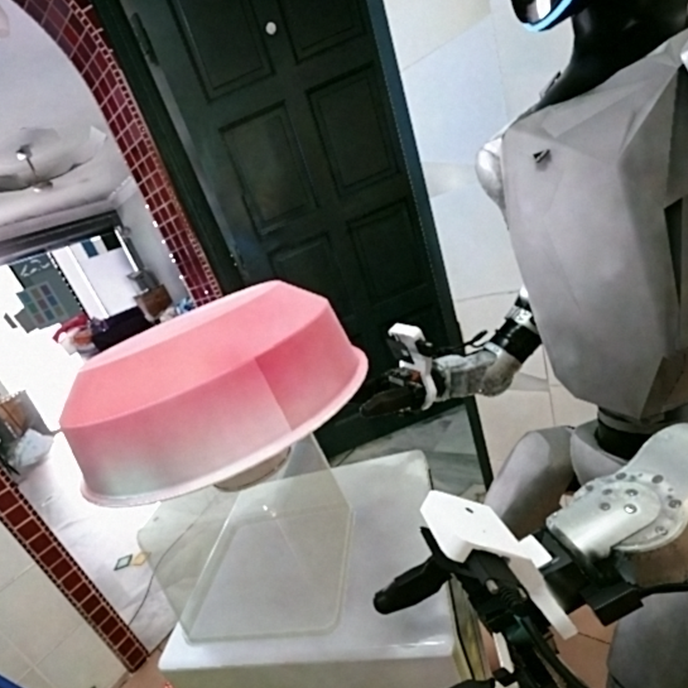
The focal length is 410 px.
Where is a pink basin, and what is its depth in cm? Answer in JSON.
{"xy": [183, 399], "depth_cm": 25.7}
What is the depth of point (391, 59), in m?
0.850
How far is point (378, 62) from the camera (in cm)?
143.6
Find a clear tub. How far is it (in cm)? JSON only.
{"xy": [287, 568], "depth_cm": 35.1}
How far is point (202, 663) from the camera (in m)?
0.402
